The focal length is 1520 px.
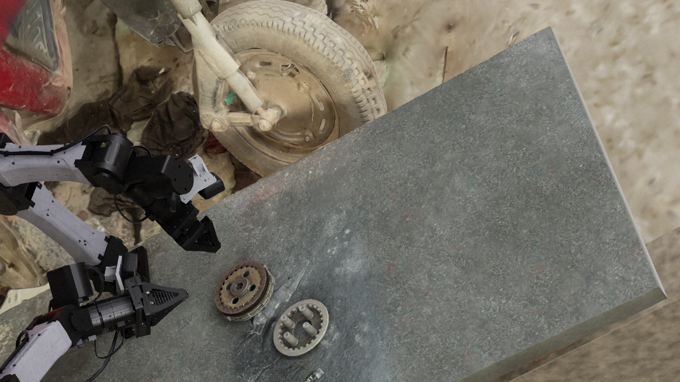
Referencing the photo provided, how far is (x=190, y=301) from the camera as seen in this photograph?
2.817 metres

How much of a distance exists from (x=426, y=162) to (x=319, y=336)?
37.3cm

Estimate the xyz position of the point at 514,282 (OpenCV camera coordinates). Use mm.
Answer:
(281, 147, 2443)

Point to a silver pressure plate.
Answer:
(303,308)

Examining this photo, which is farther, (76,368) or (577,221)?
(76,368)

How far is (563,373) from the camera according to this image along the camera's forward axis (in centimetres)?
268.0

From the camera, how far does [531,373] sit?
2.665 m

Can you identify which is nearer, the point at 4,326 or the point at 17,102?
the point at 4,326

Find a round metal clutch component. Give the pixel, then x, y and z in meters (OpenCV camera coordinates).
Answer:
(253,300), at (-0.153, 0.195, 2.692)

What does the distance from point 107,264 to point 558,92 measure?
871 mm

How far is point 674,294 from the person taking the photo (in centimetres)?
259.4

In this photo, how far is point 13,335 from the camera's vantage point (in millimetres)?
3033

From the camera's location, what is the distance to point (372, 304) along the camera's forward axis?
257.6cm

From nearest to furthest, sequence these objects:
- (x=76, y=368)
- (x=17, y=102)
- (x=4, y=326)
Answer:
1. (x=76, y=368)
2. (x=4, y=326)
3. (x=17, y=102)

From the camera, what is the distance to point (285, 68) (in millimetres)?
3038

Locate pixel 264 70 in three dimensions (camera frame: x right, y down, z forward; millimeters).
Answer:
(-152, -243, 3066)

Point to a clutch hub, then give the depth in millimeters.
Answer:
(252,278), 2726 millimeters

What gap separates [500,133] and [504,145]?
0.030 metres

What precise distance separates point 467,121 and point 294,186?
0.362 metres

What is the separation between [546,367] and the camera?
2661 millimetres
